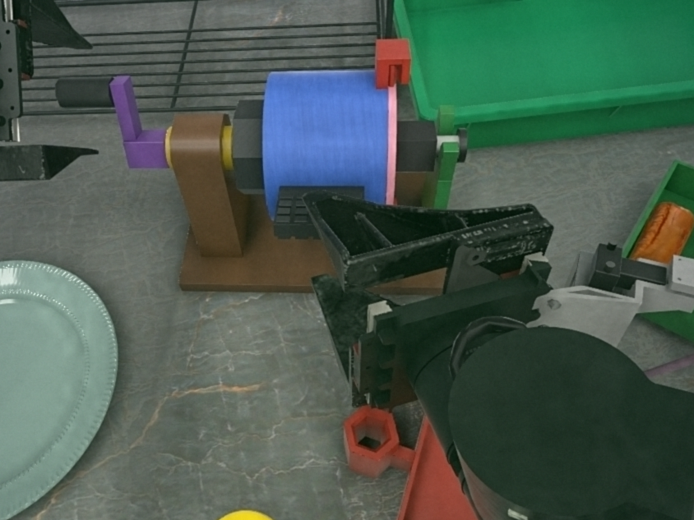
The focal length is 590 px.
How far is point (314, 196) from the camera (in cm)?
32.7
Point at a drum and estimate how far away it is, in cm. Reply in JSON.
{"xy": [330, 119], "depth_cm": 37.2}
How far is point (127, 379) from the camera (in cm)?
46.2
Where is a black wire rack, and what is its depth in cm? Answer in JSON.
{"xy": [386, 28], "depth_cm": 49.9}
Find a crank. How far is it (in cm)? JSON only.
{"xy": [74, 89], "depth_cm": 40.7}
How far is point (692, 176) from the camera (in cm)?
47.1
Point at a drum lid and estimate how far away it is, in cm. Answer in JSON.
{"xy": [417, 154], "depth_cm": 40.7}
